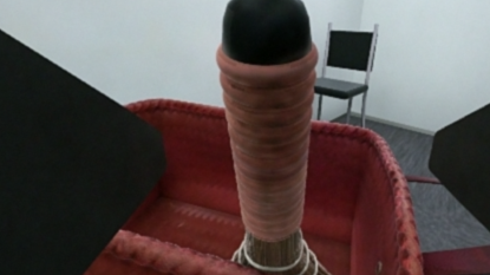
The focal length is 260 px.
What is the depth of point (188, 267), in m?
0.14
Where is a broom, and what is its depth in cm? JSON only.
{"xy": [257, 18], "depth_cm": 5.5}
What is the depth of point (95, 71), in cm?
108.3
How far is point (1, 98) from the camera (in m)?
0.03
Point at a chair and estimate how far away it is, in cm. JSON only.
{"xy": [345, 91], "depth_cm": 185.1}
